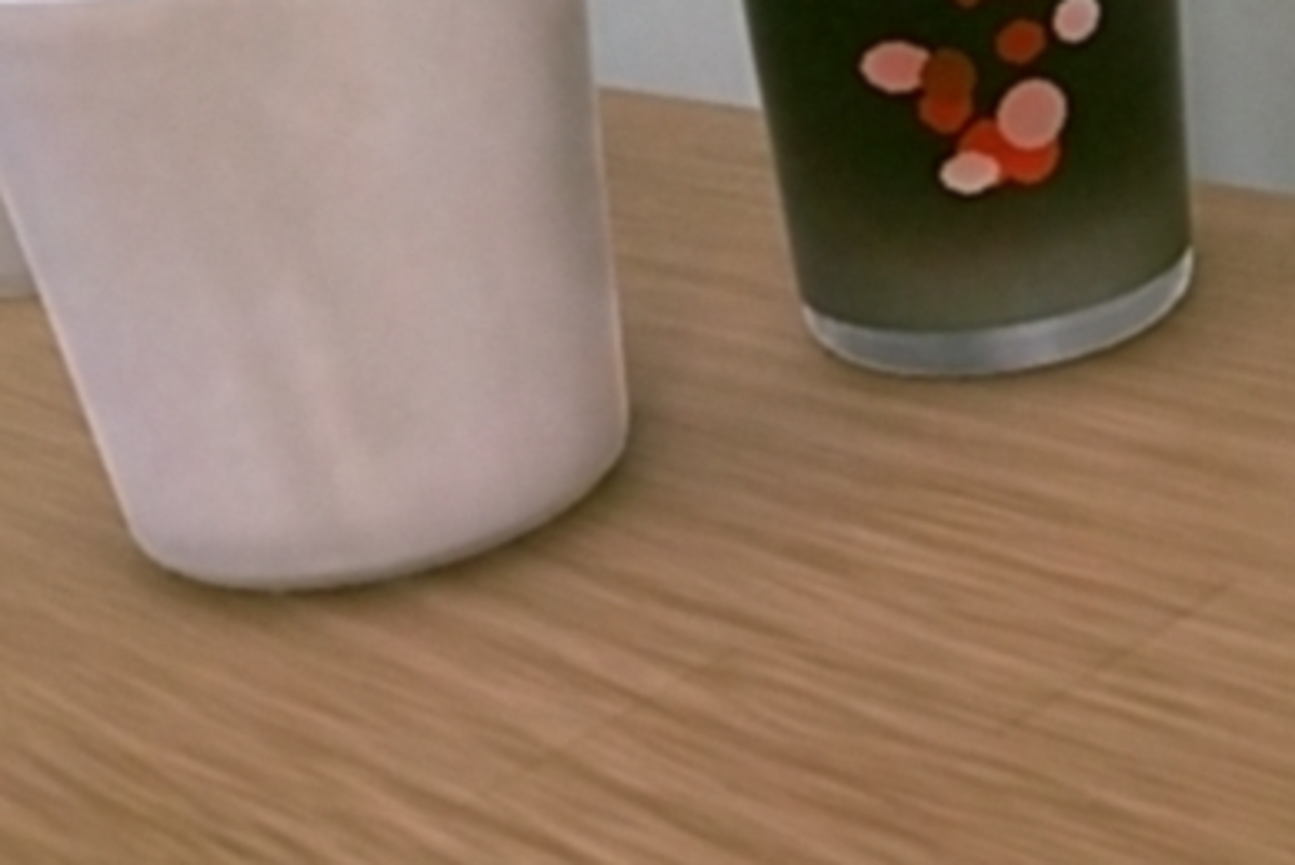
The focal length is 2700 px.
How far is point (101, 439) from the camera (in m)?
0.355
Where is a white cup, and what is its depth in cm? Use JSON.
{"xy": [395, 302], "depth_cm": 32.9}
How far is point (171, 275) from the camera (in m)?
0.326
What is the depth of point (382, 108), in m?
0.317
